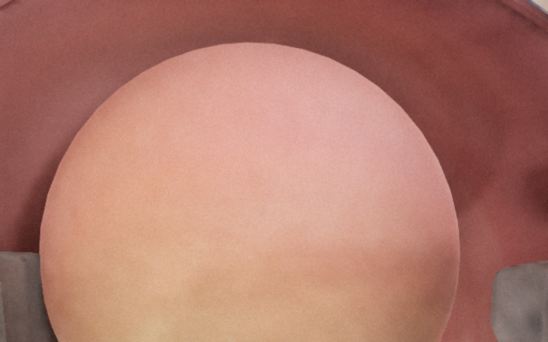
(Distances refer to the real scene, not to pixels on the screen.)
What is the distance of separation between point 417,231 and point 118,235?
0.137 ft

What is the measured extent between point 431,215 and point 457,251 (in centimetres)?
1.2

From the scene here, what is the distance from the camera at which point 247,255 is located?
0.080m

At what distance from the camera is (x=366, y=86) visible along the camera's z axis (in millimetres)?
97

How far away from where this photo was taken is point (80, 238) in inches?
3.38

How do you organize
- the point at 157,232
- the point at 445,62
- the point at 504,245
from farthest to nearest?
the point at 504,245
the point at 445,62
the point at 157,232

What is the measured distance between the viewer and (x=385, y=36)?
108mm

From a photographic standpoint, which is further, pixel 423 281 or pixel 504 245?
pixel 504 245

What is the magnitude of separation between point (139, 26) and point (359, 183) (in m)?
0.049

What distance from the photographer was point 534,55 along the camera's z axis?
92 millimetres

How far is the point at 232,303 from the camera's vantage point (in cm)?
8.3

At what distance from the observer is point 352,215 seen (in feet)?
0.269

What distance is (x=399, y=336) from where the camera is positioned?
3.52 inches

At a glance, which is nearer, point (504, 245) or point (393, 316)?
point (393, 316)

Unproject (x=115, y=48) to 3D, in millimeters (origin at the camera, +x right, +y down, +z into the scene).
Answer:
(-28, -22, 110)

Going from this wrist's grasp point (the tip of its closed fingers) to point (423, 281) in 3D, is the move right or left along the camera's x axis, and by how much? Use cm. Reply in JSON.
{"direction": "right", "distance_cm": 2.1}

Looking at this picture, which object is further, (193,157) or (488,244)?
(488,244)

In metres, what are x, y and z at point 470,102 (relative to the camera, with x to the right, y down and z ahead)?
(0.037, -0.013, 0.115)

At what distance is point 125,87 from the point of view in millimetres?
99

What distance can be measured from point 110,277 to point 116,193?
0.037 feet

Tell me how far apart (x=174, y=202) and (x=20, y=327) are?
3.4cm

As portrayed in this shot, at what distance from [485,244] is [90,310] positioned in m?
0.089

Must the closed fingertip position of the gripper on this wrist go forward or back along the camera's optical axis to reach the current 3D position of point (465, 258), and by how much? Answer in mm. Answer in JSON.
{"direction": "forward", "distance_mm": 33}

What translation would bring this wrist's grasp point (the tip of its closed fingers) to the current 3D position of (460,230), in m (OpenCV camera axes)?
(0.042, -0.008, 0.031)

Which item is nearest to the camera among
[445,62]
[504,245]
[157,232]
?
[157,232]

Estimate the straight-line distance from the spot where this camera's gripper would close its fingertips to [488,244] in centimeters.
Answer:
5.5

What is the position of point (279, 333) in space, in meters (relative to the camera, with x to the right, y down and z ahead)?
(0.001, 0.023, 0.086)
